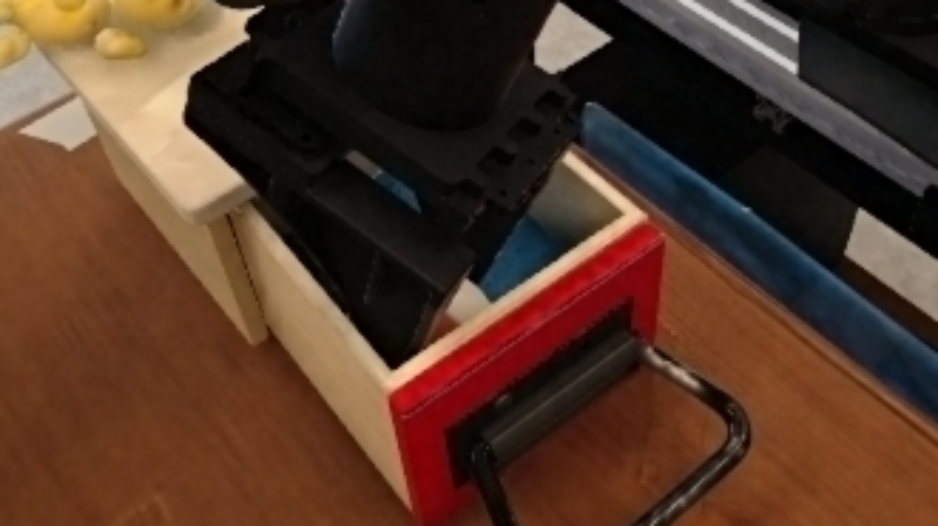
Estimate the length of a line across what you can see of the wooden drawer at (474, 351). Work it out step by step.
Real size ≈ 13.4 cm
Edge pixels: (358, 440), (648, 220)
Size in the image = √((648 - 358)² + (440 - 220)²) = 364 px
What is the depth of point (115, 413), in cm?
43.5
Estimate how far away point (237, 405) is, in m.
0.433
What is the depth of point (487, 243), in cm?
39.1
